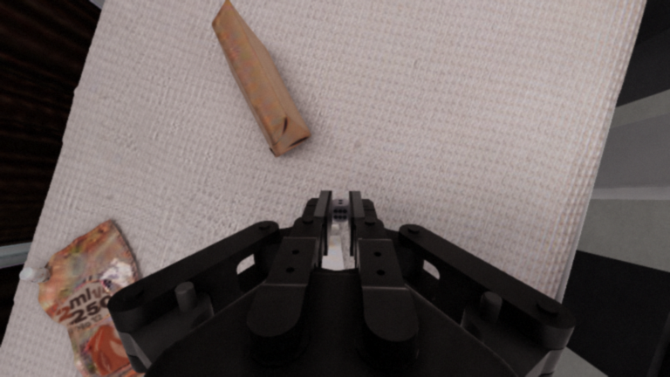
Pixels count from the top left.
Find the depth of point (511, 177). Answer in centimetres.
29.1
Compute the norm of the vector from the brown cardboard box at pixel (255, 80) to point (541, 24). Answer in centimetres.
32.5
Please tell me the depth of the brown cardboard box at pixel (255, 80) as seen from the camera. Answer in centimetres.
22.0
Please compute the straight-line distance between point (564, 125) and point (362, 48). Answer in centimetres.
24.5
Say how far point (631, 345) is from point (511, 177). Answer in centimetres.
24.2
